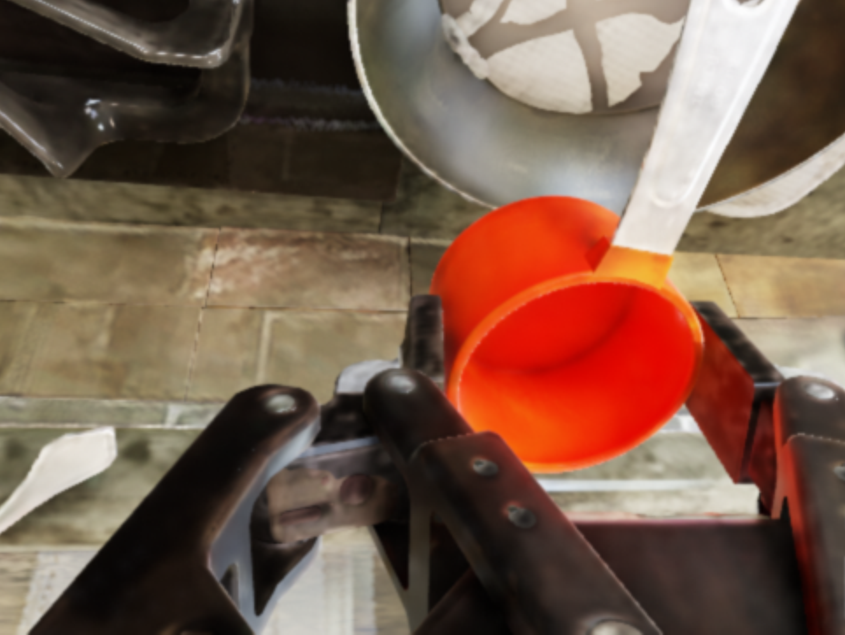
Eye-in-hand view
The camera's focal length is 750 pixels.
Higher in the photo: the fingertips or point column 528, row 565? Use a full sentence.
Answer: In the photo, the fingertips appear higher than point column 528, row 565.
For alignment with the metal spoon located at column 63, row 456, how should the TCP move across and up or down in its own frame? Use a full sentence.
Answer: Aligning the claw with the metal spoon located at column 63, row 456 in the gripper's own frame takes 125 mm left and 44 mm down.
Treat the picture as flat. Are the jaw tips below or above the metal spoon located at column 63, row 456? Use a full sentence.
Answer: The jaw tips appear above the metal spoon located at column 63, row 456 in the picture.
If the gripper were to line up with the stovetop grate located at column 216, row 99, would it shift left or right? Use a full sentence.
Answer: To reach the stovetop grate located at column 216, row 99, the hand has to go left.
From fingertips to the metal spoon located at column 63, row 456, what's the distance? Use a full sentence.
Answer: Distance from the claw tips to the metal spoon located at column 63, row 456 is estimated at 135 mm.
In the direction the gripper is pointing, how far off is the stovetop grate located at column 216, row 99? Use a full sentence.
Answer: The approach-axis offset between the TCP and the stovetop grate located at column 216, row 99 is 126 mm.
